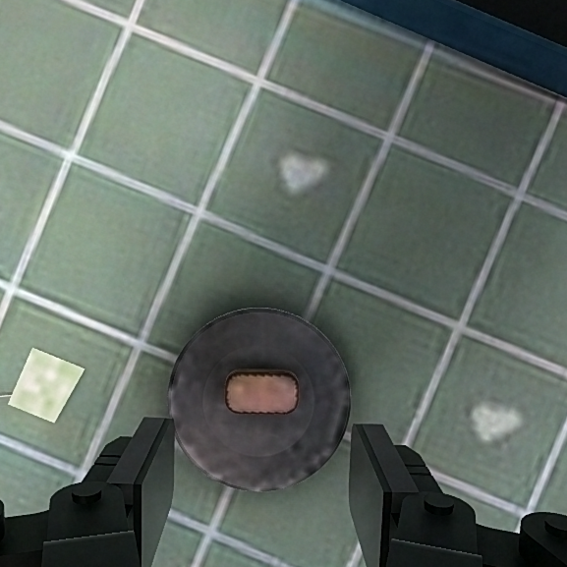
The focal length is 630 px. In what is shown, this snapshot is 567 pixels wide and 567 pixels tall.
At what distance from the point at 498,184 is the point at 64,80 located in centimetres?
15.5

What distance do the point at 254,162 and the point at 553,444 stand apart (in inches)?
5.61

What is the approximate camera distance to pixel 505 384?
0.221 meters

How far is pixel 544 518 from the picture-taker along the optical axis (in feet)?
0.350

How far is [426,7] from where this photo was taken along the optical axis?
218mm

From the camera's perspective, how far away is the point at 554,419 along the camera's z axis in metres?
0.221

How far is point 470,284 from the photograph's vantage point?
0.220 m

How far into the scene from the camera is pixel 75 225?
0.215 meters

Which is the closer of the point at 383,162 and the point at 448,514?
the point at 448,514

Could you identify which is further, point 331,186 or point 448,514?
point 331,186

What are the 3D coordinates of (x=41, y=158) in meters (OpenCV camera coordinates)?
(-0.084, -0.043, 0.214)

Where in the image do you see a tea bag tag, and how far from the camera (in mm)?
(47,384), 214 mm

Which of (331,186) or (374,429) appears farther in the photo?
(331,186)

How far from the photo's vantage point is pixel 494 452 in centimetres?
22.1

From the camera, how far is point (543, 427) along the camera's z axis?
0.221 m

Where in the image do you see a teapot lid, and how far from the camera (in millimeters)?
(233, 376), 194 millimeters

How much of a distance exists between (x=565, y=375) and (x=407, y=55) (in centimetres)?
12.4

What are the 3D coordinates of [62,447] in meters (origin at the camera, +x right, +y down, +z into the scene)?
(-0.077, 0.057, 0.216)

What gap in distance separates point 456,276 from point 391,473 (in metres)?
0.111
